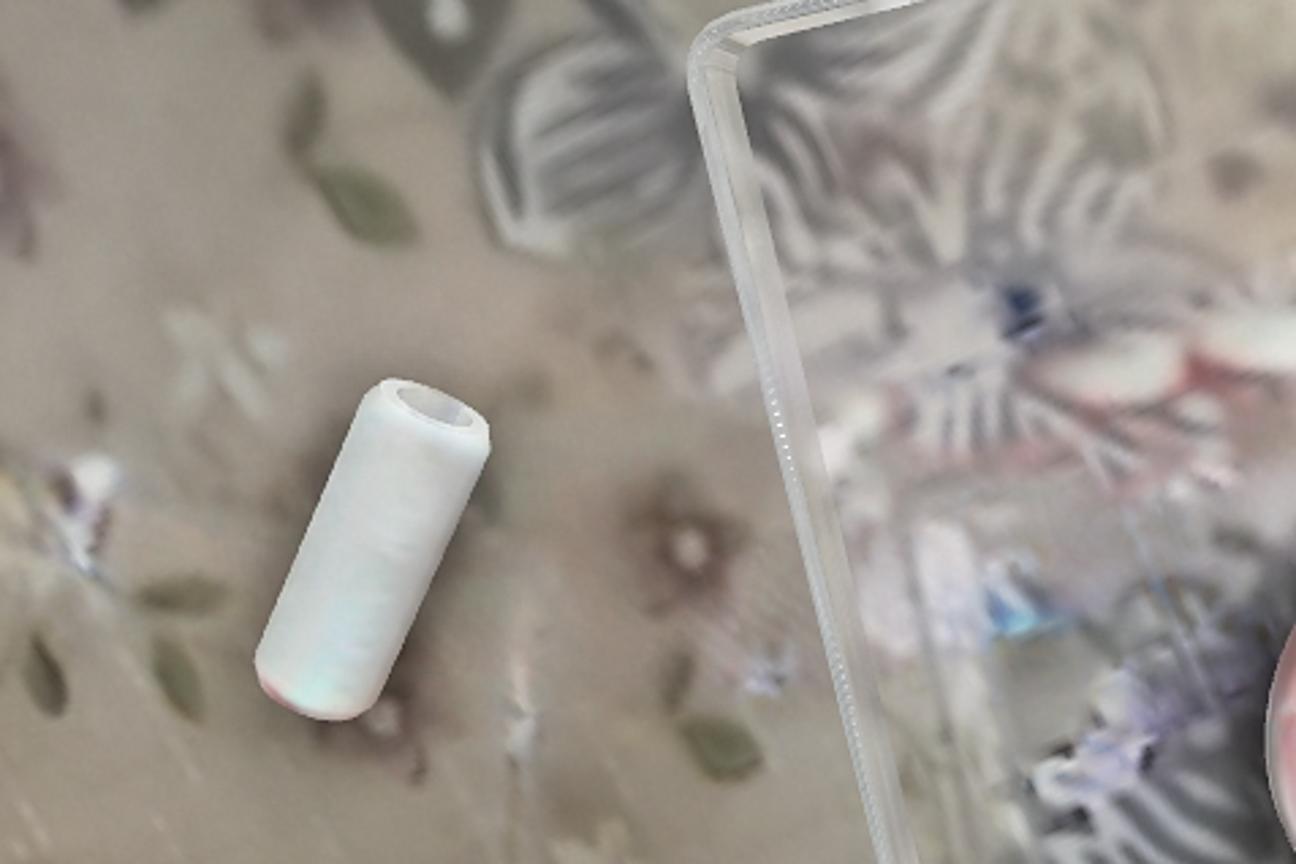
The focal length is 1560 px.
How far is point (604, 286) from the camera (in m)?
0.130
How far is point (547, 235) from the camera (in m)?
0.129
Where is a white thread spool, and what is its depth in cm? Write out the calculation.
Position in the image: (362, 517)
Endpoints: (304, 714), (440, 391)
Span in the image = √((440 − 304)² + (714 − 391)²) = 350 px
Physical span ≈ 2.9 cm
Depth = focal length × physical span ÷ span in the image = 1560 × 2.9 ÷ 350 = 12.9 cm
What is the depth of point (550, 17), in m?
0.123
